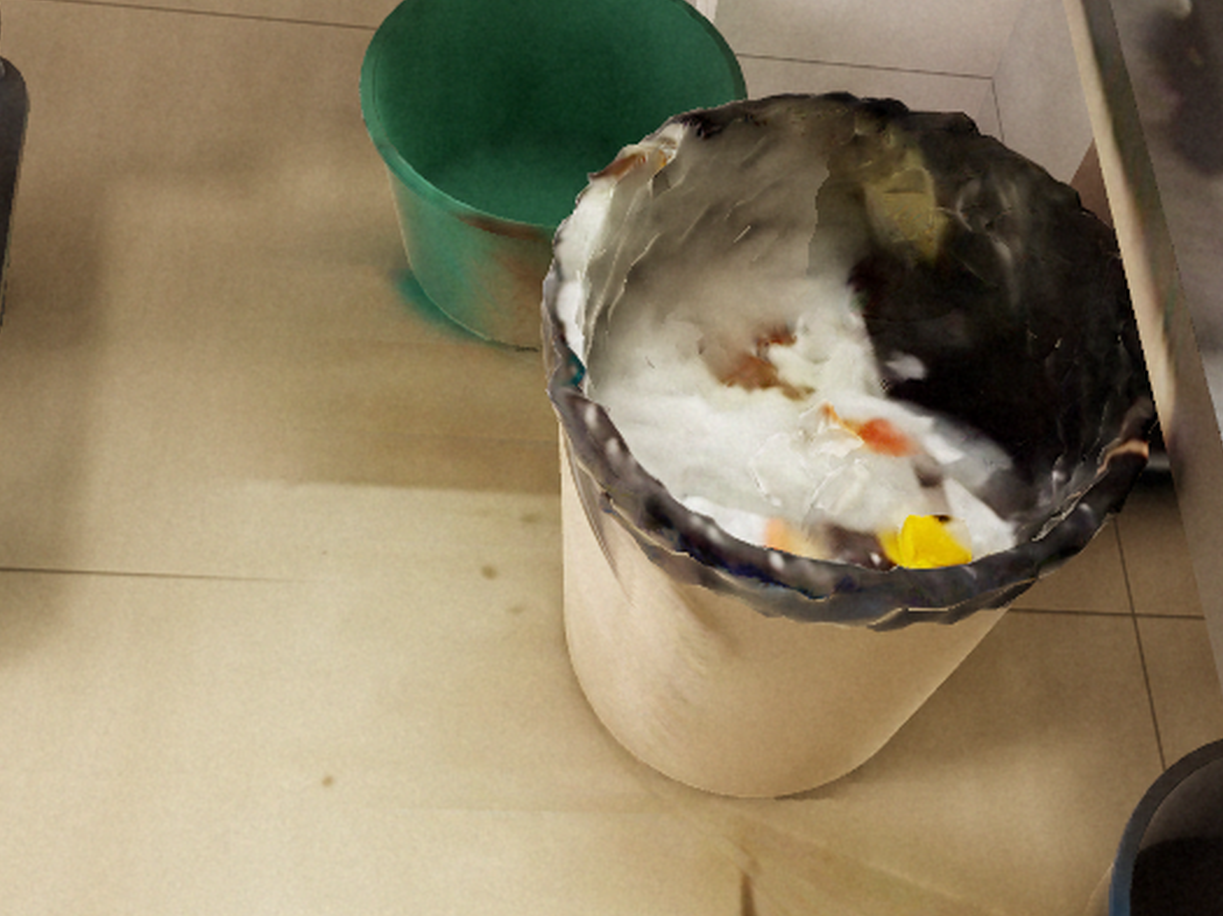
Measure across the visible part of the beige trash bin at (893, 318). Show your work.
True size ≈ 52.0 cm
Edge pixels: (826, 93), (880, 745)
Size in pixels = √((880 - 826)² + (745 - 93)²) = 654 px
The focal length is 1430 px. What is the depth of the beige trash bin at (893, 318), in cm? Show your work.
Distance from the camera = focal length × true size / size in pixels = 1430 × 52.0 / 654 = 113.7 cm
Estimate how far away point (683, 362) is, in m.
1.128
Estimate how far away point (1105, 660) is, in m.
1.427
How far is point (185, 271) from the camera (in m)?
1.530
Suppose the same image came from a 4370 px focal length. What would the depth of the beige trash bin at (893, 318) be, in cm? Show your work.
Distance from the camera = focal length × true size / size in pixels = 4370 × 52.0 / 654 = 347.5 cm
